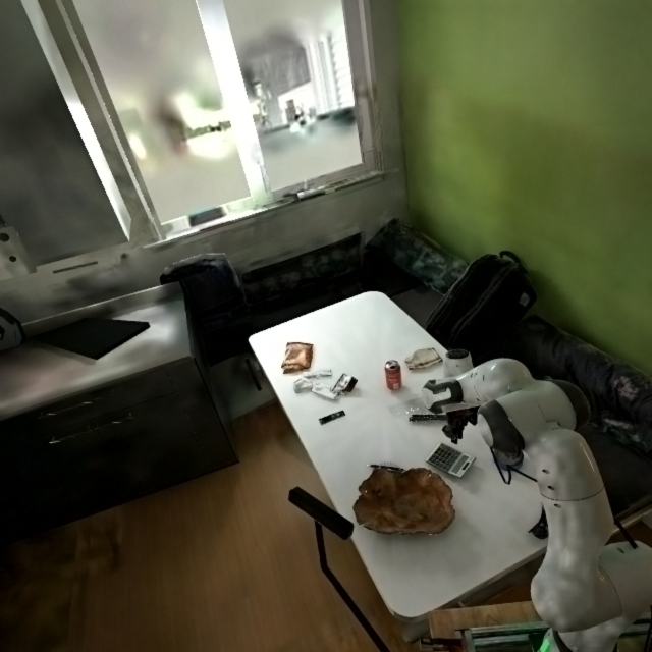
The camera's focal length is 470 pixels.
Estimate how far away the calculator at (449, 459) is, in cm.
166.3
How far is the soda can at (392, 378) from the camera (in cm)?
198.6
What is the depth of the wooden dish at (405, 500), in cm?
145.4
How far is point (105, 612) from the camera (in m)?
2.14
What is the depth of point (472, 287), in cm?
224.6
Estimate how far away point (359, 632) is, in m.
1.91
